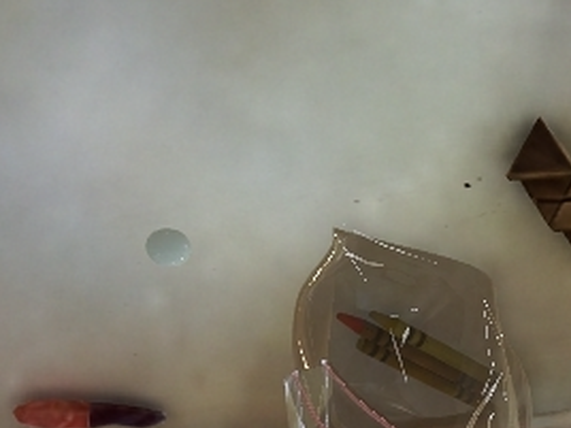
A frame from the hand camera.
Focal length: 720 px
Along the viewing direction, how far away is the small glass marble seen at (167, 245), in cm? The small glass marble seen at (167, 245) sits 29.9 cm from the camera.
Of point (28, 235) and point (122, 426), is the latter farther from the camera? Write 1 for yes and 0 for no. 1
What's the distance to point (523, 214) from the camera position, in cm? Along the camera's viewing axis, point (523, 214) is 29.5 cm out.
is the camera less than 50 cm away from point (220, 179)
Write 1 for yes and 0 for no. 1
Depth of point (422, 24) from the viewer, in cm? Looking through the camera, point (422, 24) is about 24.9 cm away.
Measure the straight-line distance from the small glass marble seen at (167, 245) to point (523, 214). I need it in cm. The 3D distance between the small glass marble seen at (167, 245) and point (523, 214) comes to 14.8 cm.
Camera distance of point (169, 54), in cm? Point (169, 54) has a depth from the camera of 25.8 cm.
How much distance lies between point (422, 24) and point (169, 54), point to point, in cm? The 3D distance between point (422, 24) and point (169, 54) comes to 9.0 cm.
